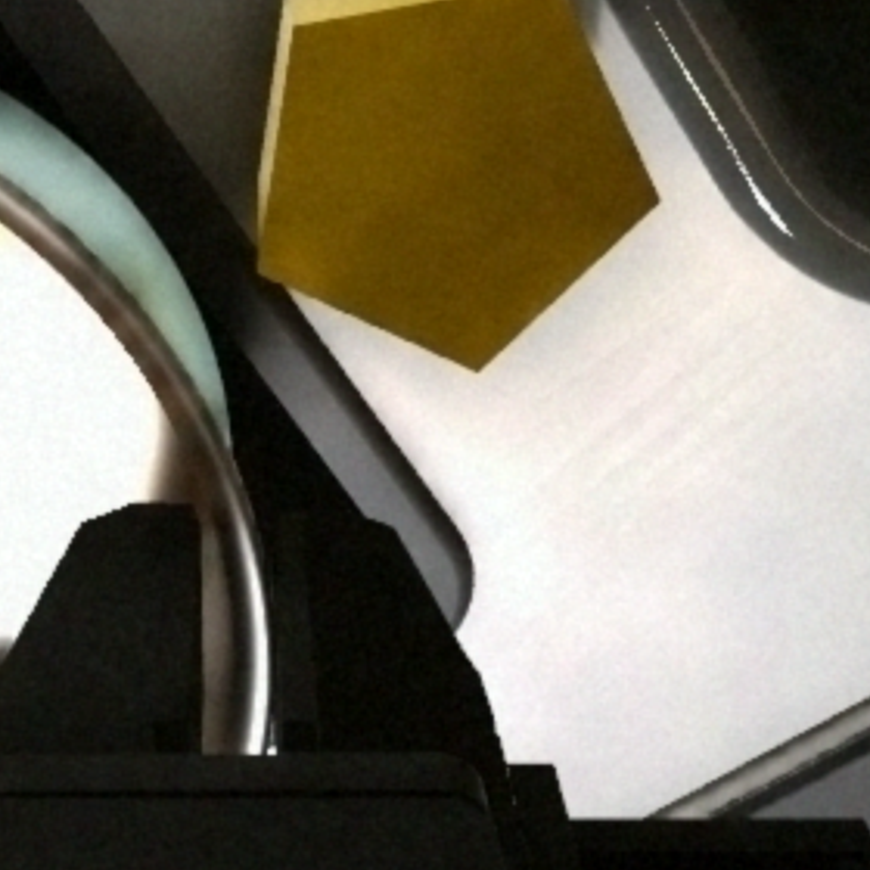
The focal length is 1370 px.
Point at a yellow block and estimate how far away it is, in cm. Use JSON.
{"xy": [383, 91], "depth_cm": 13.0}
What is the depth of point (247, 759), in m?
0.073
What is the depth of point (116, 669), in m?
0.111
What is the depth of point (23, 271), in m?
0.172
